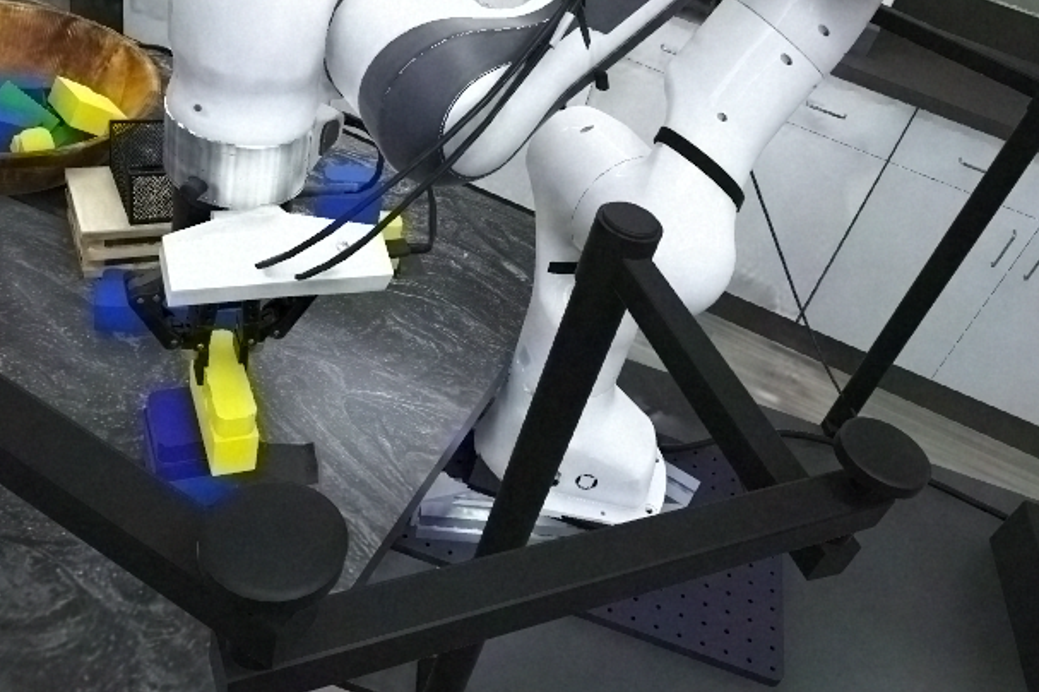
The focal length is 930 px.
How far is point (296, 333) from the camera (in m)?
0.937
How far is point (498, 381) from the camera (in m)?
0.985
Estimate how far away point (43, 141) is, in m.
0.930
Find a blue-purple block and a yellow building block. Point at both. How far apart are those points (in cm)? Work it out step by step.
Blue-purple block: at (178, 413), depth ≈ 72.0 cm
Yellow building block: at (225, 451), depth ≈ 67.0 cm
Gap in the image plane ≈ 5.5 cm
Depth gap = 72.0 - 67.0 = 5.0 cm
Total distance = √(gap in the image plane² + depth gap²) = √(5.5² + 5.0²) = 7.4 cm
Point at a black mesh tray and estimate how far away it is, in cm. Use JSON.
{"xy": [125, 173], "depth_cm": 89.2}
